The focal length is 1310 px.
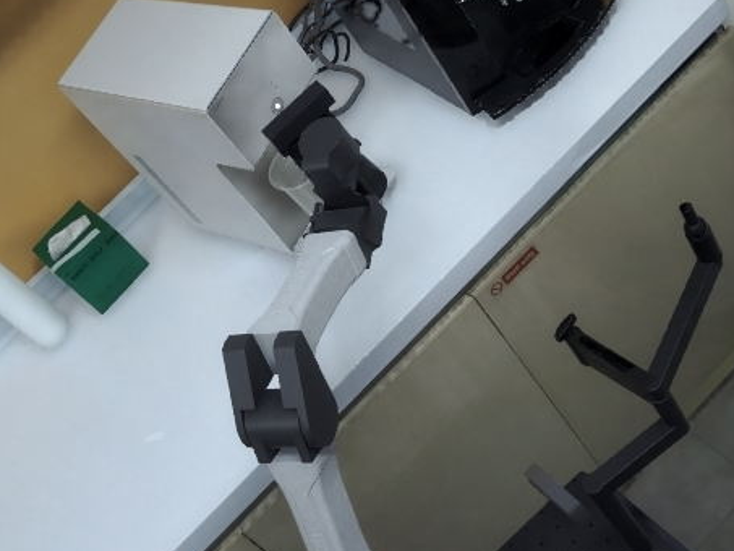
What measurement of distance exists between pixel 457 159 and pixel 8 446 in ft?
2.746

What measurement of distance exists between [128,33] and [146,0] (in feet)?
0.203

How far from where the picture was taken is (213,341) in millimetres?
1986

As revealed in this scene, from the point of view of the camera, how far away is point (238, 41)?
1.714 m

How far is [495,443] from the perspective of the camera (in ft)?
6.959

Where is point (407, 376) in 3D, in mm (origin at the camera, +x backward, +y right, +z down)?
(-1926, 58, 146)

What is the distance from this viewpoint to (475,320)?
6.407 feet

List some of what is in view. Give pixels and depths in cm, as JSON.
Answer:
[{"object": "water dispenser", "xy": [143, 55], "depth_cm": 180.1}, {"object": "white paper towel roll", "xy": [52, 329], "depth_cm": 212.3}, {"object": "green tissue box", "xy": [94, 268], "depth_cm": 208.6}]

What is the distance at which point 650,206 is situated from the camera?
2.063 meters

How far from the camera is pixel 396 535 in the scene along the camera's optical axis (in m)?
2.088

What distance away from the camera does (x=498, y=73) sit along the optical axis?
1.947 m

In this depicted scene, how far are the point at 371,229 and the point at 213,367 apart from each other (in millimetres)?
540

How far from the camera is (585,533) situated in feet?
5.434

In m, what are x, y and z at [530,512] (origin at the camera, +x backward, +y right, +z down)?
(-2.270, 0.274, 0.399)
